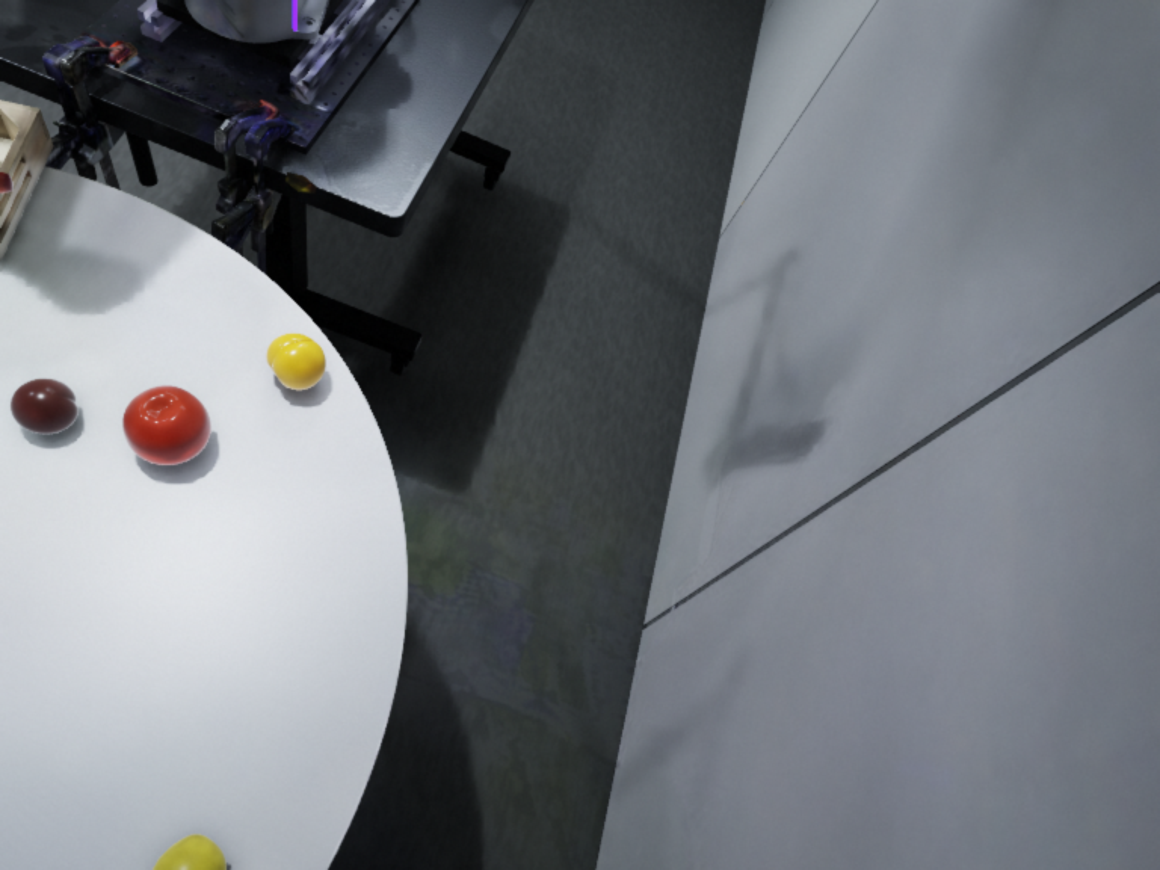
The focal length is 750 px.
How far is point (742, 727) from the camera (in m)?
1.027
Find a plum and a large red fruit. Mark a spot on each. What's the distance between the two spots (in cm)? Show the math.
Plum: pixel (40, 401), depth: about 68.7 cm
Large red fruit: pixel (174, 426), depth: about 69.4 cm
Difference across the image: about 12.1 cm
Depth difference = 69.4 - 68.7 = 0.7 cm
Total distance = sqrt(difference across the image^2 + depth difference^2) = sqrt(12.1^2 + 0.7^2) = 12.1 cm
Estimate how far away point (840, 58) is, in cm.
172.1
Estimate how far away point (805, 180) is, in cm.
163.9
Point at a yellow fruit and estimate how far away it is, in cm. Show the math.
Position in the image: (286, 360)
Edge pixels: (275, 339), (317, 381)
Size in the image = sqrt((317 - 275)^2 + (381 - 339)^2) = 59 px
Actual size: about 6.1 cm
Distance = focal length * actual size / size in the image = 750 * 6.1 / 59 = 77.5 cm
